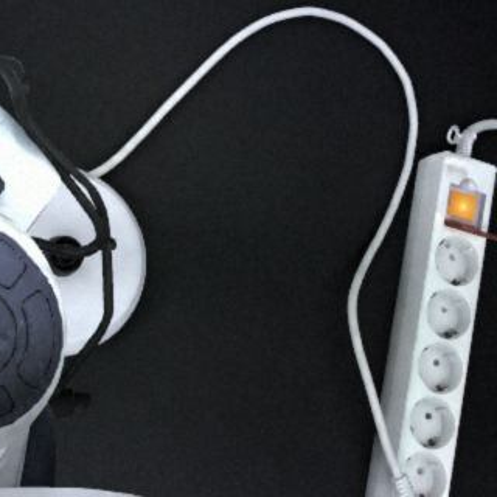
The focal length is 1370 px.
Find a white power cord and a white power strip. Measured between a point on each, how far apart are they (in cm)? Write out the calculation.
White power cord: at (393, 204), depth ≈ 107.5 cm
White power strip: at (452, 221), depth ≈ 105.1 cm
Difference across the image ≈ 4.2 cm
Depth difference = 107.5 − 105.1 = 2.4 cm
Straight-line distance = √(difference across the image² + depth difference²) = √(4.2² + 2.4²) = 4.8 cm
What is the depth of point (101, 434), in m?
0.978
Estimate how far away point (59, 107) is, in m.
1.001
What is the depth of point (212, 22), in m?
1.051
